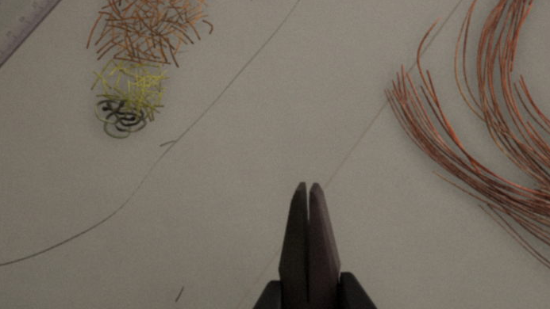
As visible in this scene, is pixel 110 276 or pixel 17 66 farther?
pixel 17 66

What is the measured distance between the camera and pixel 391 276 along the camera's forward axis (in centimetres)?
21.2

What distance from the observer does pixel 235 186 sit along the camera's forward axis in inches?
8.82

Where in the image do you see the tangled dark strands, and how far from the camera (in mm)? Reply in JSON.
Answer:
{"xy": [108, 103], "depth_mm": 230}

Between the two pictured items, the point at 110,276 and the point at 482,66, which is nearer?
the point at 110,276

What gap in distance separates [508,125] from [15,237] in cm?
24.7

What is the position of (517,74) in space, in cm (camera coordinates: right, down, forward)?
(13.1, -4.4, 23.9)

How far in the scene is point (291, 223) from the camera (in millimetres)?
110

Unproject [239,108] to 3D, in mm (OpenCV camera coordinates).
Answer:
(-18, -23, 235)

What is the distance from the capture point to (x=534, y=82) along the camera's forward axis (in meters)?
0.237

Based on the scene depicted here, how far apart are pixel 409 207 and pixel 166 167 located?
0.396 feet

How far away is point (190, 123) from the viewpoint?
233mm

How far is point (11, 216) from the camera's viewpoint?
221mm

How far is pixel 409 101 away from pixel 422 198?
52 mm

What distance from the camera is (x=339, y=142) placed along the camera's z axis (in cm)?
23.0

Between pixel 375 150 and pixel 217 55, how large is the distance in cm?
9.6

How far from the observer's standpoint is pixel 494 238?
21.6 centimetres
